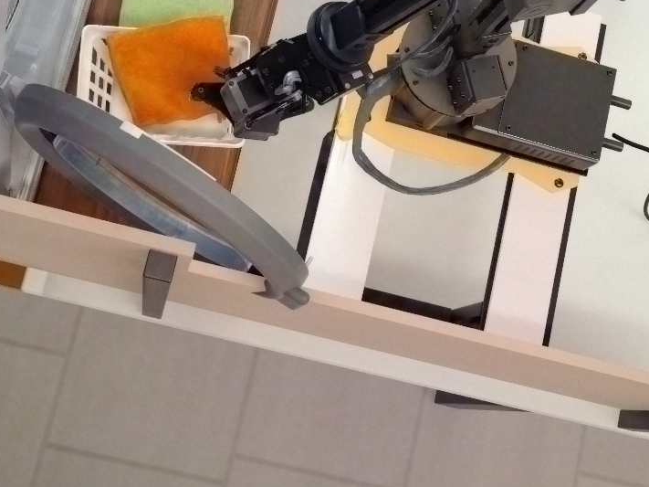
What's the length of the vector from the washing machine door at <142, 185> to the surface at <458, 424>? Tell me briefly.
Somewhere around 1211 mm.
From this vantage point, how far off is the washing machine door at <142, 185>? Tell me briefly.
Maybe 831 mm.
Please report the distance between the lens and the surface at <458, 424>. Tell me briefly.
Somewhere near 1924 mm.
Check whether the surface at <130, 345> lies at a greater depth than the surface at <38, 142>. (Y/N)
Y
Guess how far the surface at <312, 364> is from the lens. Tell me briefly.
Approximately 1896 mm.
